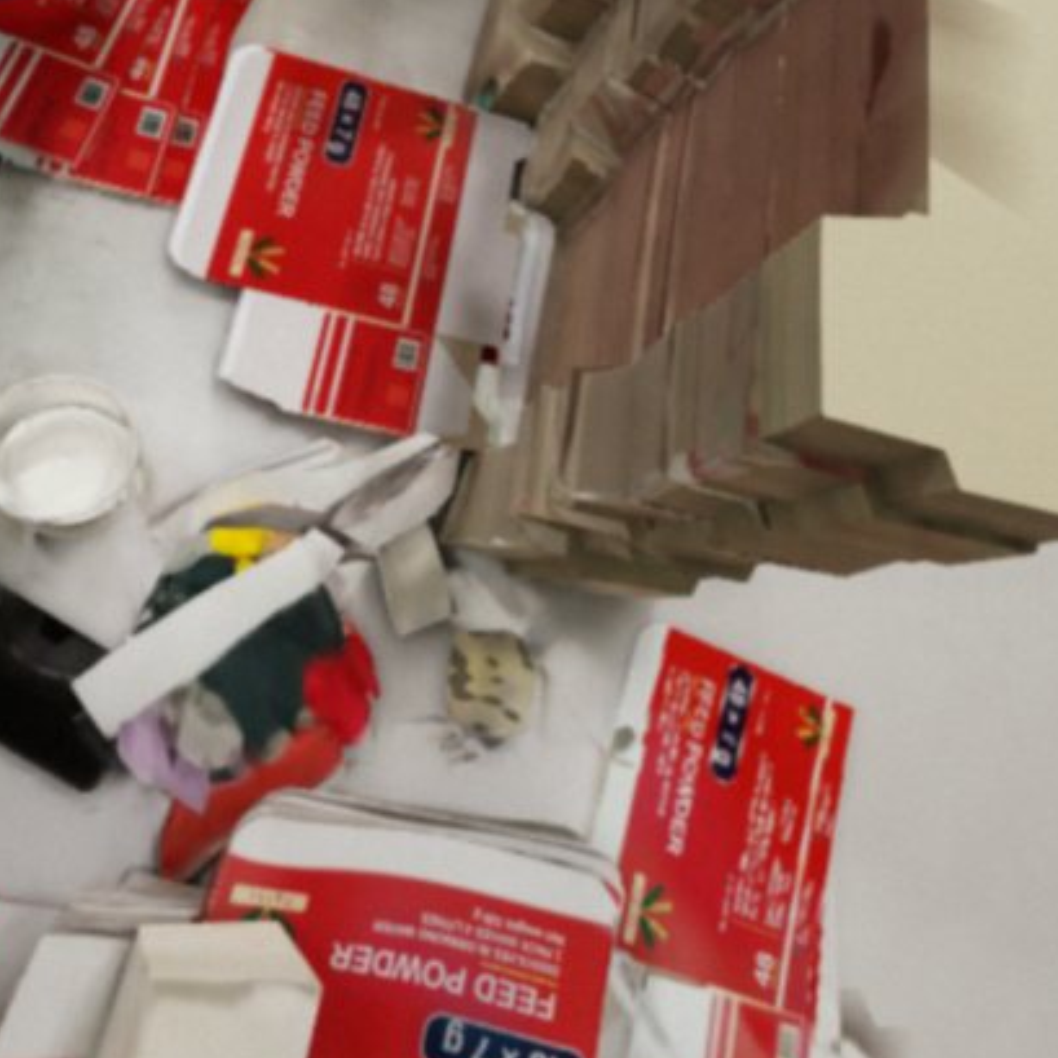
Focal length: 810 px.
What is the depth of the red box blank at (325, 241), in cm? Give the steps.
True size ≈ 25.9 cm
Edges: (191, 212), (512, 282)
Size in the image = sqrt((512 - 191)^2 + (282 - 212)^2) = 329 px
Depth = focal length * true size / size in the image = 810 * 25.9 / 329 = 63.8 cm
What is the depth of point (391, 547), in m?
0.607
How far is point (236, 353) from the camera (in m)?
0.612
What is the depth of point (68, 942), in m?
0.401
